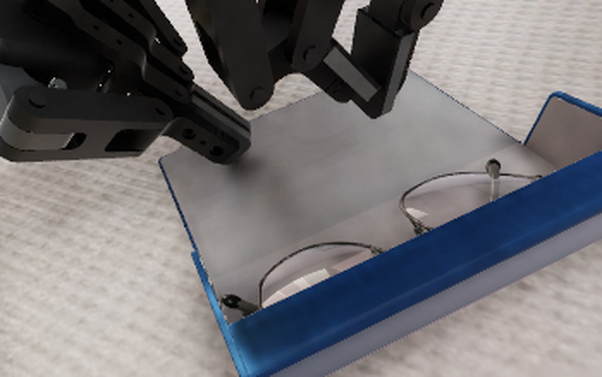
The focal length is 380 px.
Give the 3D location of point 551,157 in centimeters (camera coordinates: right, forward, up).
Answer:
(10.0, 18.7, 1.2)

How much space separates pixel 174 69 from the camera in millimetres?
166

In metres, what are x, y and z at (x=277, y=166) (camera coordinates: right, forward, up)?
(-0.016, 0.194, 0.010)

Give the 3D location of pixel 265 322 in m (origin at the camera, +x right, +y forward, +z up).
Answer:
(-0.012, 0.109, -0.039)

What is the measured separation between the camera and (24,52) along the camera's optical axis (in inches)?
4.36

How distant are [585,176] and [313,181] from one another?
0.312 feet

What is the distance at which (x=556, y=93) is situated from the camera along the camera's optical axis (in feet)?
0.574

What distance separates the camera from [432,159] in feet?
0.634

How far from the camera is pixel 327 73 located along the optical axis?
0.441 ft

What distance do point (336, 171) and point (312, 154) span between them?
1.7 centimetres

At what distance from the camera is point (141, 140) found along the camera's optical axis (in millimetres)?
146

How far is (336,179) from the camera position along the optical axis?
0.187 m

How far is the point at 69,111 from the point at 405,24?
0.113 metres

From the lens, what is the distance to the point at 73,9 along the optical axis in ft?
0.408

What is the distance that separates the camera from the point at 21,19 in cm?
11.4

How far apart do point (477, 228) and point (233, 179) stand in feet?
0.353

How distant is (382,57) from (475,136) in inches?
3.12

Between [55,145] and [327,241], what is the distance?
10.9 cm
